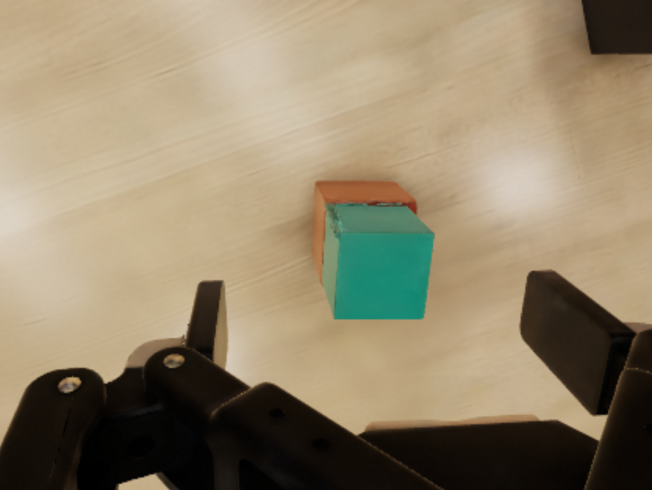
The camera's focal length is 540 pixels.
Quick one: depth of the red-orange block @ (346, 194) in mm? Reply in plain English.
The camera is separated from the red-orange block @ (346, 194) by 303 mm.
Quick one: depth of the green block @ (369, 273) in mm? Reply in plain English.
The camera is separated from the green block @ (369, 273) by 257 mm.
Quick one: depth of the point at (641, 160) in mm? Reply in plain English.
The camera is separated from the point at (641, 160) by 363 mm.
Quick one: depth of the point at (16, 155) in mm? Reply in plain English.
The camera is separated from the point at (16, 155) by 304 mm.
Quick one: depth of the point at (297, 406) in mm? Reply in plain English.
The camera is separated from the point at (297, 406) by 87 mm.
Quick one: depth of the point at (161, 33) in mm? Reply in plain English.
The camera is separated from the point at (161, 33) by 295 mm.
